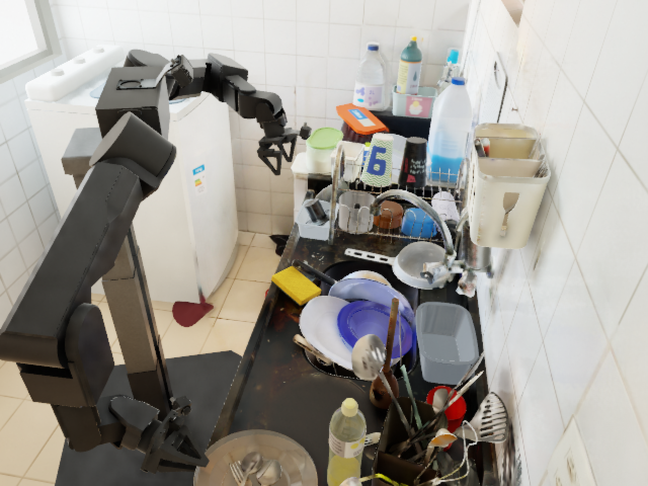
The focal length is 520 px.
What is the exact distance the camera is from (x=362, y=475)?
0.964m

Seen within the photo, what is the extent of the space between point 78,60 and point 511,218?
2.071 meters

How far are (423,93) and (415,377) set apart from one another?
162.0 cm

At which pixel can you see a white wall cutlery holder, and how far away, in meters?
(508,141), 0.870 meters

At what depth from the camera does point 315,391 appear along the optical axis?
1.118 m

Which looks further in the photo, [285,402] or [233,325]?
[233,325]

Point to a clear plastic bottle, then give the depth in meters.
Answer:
(373, 68), 2.309 meters

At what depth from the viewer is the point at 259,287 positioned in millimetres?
2663

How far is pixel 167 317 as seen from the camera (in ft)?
8.080

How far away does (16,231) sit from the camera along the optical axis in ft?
7.868

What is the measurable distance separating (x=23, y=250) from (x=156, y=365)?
4.632 feet

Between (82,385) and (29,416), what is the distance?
1.568 meters

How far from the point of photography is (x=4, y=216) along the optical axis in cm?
231.1

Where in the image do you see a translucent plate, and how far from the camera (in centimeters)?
(300, 469), 93.9 centimeters

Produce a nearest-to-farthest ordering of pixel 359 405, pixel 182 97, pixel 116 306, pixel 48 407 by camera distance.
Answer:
1. pixel 359 405
2. pixel 116 306
3. pixel 182 97
4. pixel 48 407

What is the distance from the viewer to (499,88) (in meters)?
1.289

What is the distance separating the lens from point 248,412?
3.508 feet

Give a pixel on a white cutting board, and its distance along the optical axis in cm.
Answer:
(495, 100), 130.8 cm

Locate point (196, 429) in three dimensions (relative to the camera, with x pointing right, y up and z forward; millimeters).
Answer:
(-417, -614, 1698)

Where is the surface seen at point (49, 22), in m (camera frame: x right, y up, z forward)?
(-1.324, 1.061, 2.490)

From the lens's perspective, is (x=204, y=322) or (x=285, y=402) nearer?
(x=285, y=402)
